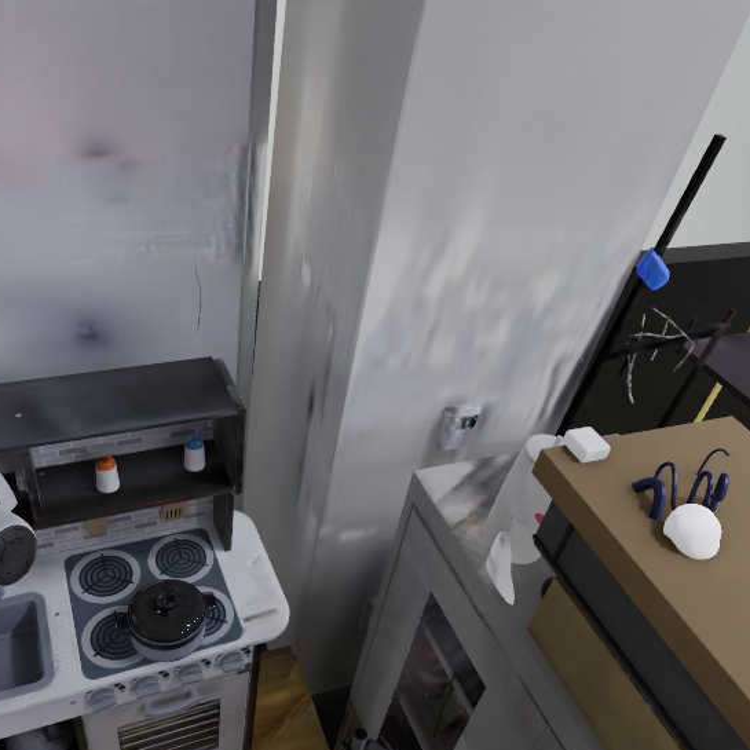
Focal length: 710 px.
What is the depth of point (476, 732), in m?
1.171
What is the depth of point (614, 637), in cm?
85.2
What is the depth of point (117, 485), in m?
1.118
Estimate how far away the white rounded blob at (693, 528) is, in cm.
77.0
